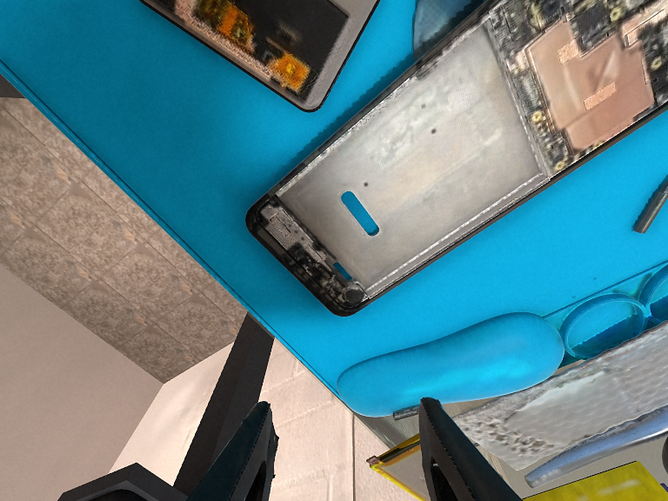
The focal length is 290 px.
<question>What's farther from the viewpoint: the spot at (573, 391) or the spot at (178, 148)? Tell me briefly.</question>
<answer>The spot at (573, 391) is the farther one.</answer>
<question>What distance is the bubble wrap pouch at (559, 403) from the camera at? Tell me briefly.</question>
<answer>Roughly 180 mm.</answer>
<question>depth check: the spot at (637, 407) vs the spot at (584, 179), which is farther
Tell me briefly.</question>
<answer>The spot at (637, 407) is the farther one.</answer>
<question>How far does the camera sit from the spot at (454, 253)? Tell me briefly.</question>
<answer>The depth is 140 mm.</answer>
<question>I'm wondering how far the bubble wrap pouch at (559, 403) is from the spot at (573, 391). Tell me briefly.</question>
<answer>Somewhere around 14 mm.</answer>
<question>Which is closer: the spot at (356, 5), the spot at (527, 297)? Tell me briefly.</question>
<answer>the spot at (356, 5)</answer>
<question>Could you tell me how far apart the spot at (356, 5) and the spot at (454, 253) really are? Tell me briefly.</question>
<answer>That's roughly 107 mm.</answer>
